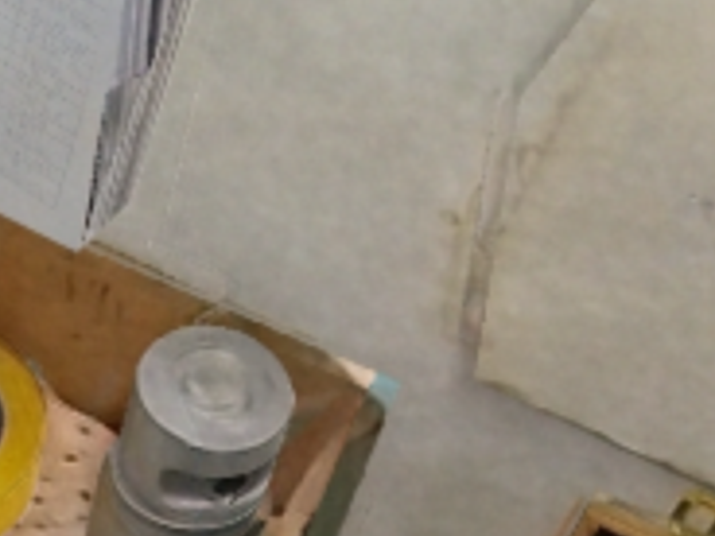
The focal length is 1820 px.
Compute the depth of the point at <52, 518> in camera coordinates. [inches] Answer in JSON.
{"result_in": 40.6}

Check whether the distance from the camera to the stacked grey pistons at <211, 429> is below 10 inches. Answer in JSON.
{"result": false}

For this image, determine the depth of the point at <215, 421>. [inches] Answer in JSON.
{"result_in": 34.7}

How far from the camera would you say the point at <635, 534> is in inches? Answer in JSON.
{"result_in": 40.1}

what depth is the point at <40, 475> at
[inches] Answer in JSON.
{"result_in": 41.3}

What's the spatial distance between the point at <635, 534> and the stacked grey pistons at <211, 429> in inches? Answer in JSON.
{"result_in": 10.6}

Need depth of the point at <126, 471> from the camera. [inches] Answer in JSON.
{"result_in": 36.1}

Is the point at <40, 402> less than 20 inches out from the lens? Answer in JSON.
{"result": false}

